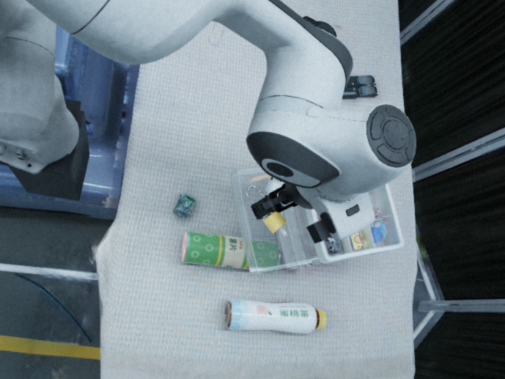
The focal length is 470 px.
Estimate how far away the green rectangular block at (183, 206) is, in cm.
102.5
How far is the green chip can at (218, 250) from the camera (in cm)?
101.8
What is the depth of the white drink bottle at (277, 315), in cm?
101.6
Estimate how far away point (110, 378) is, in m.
0.92
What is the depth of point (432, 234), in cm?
183.1
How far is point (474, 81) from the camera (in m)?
1.56
